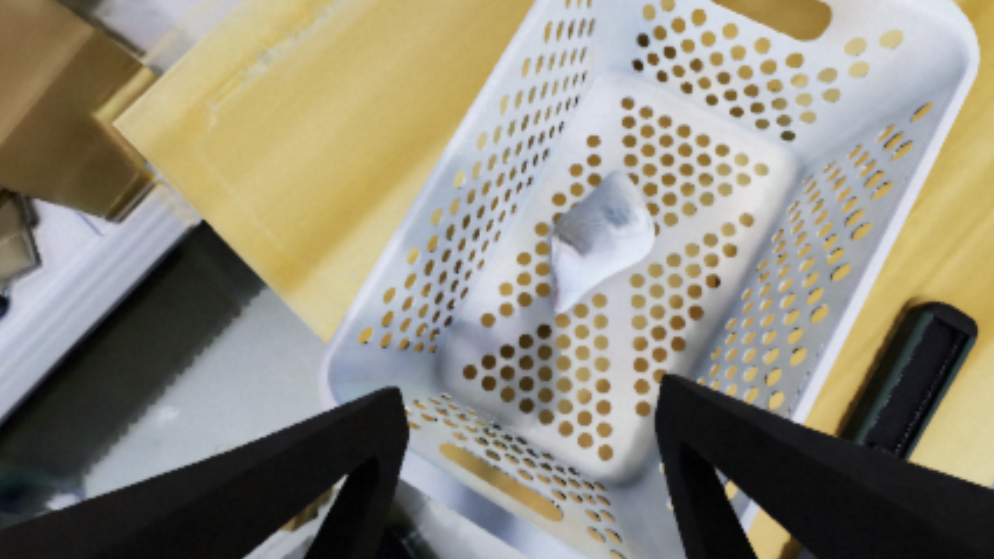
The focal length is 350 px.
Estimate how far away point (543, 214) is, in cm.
23.4
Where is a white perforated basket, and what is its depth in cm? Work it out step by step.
Position in the image: (562, 548)
Endpoints: (463, 120), (844, 340)
Size in pixels = sqrt((844 - 463)^2 + (340 - 120)^2) = 440 px
Real size ≈ 18.0 cm
Distance from the camera = focal length * real size / size in pixels = 350 * 18.0 / 440 = 14.3 cm
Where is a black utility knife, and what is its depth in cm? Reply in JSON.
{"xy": [934, 368], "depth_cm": 21.0}
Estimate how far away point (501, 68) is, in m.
0.153
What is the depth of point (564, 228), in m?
0.206
